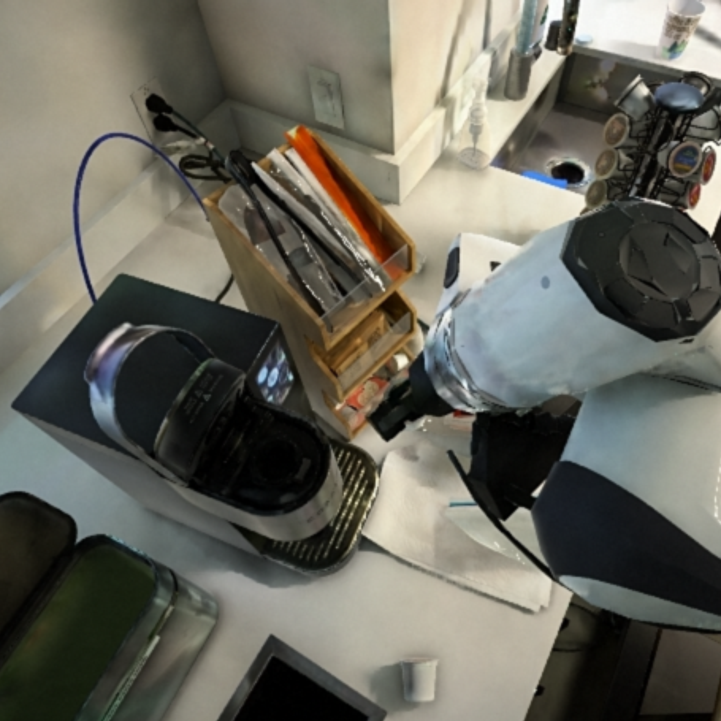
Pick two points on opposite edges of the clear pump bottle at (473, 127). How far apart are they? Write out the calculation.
Real size ≈ 17.4 cm
Edges: (473, 84), (473, 169)
Size in pixels = 169 - 84 = 85 px
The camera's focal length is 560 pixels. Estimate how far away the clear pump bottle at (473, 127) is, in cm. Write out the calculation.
Depth = focal length × real size / size in pixels = 560 × 17.4 / 85 = 114.6 cm
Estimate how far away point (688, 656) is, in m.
1.360
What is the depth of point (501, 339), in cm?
29.4
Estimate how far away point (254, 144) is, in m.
1.288
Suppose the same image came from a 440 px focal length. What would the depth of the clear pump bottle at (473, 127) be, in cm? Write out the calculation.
Depth = focal length × real size / size in pixels = 440 × 17.4 / 85 = 90.1 cm
